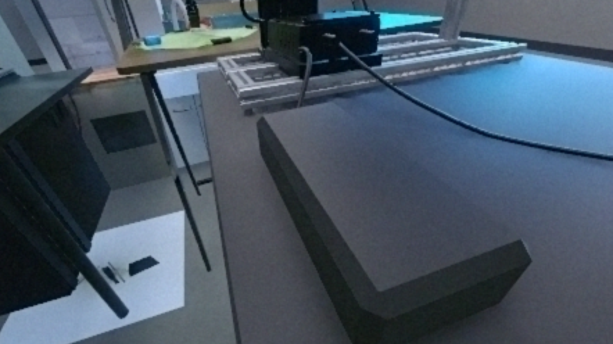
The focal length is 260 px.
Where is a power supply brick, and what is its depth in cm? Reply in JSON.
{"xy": [384, 229], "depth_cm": 8.8}
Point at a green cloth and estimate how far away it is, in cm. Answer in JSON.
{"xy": [221, 39], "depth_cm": 58.0}
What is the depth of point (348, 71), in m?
0.278
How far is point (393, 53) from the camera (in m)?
0.373
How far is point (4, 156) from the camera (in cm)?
48.0
